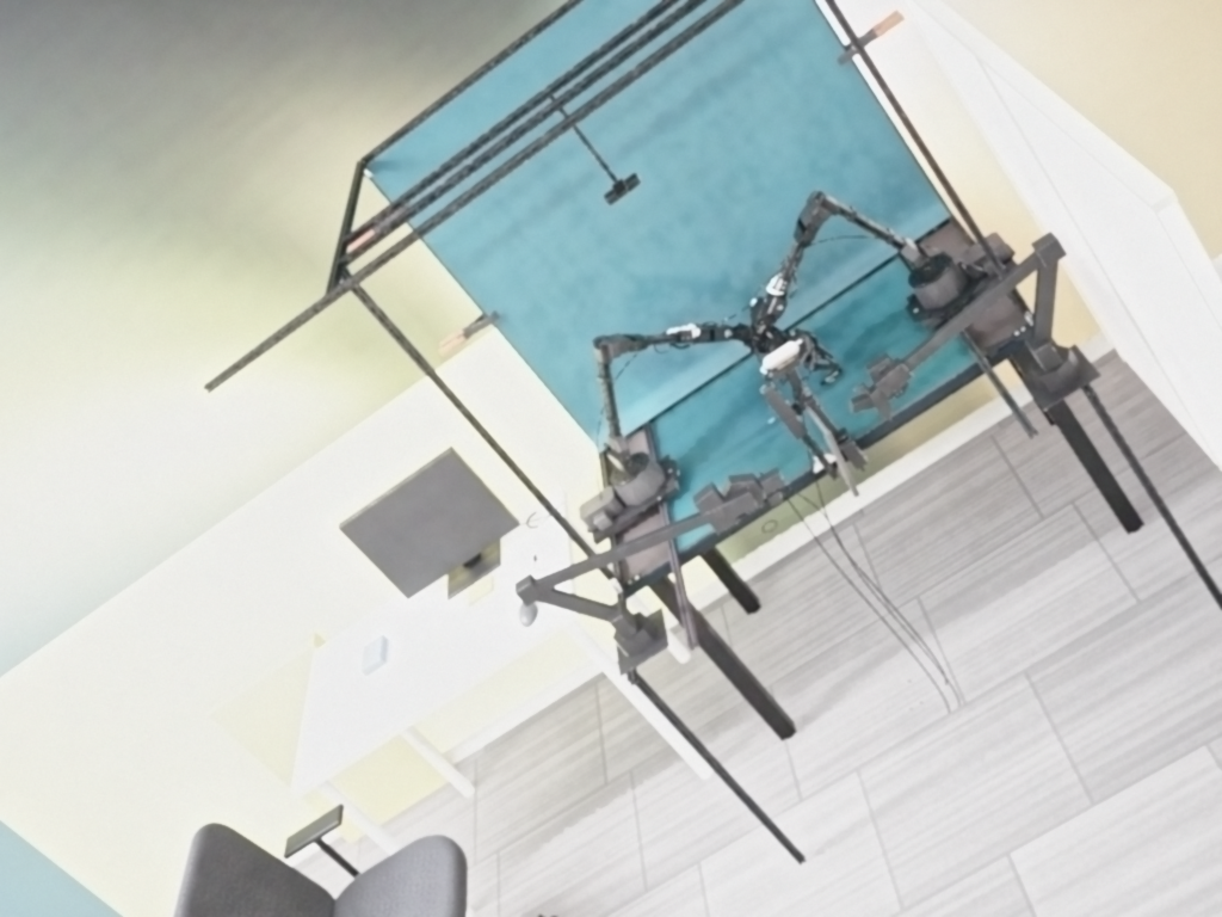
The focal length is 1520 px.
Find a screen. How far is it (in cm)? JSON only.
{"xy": [457, 534], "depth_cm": 439.9}
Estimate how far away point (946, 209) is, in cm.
417.5
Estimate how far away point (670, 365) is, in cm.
436.4
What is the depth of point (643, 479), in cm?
400.1
